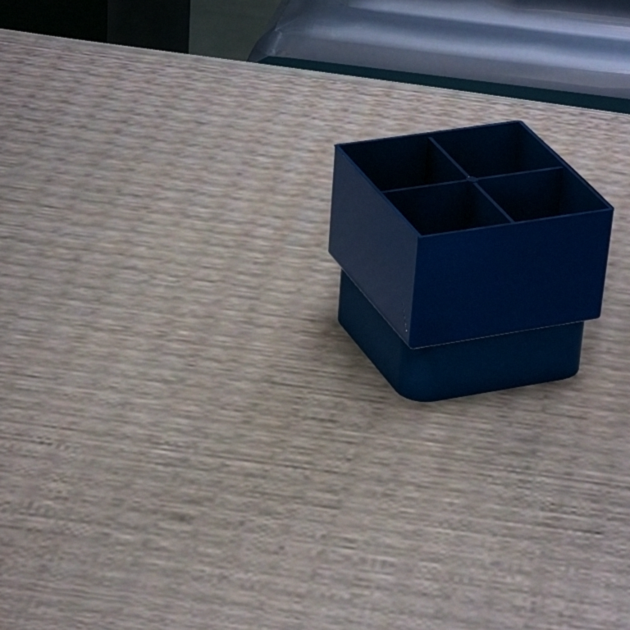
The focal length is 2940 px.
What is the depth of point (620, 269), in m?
0.95
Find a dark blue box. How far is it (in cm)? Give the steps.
Position in the image: (471, 207)
Edge pixels: (340, 278), (610, 243)
Size in the image = √((610 - 340)² + (278 - 243)²) = 272 px
Physical size ≈ 8.6 cm
Depth = focal length × physical size / size in the image = 2940 × 8.6 / 272 = 93.0 cm
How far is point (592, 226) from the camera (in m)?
0.86
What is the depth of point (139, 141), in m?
1.00
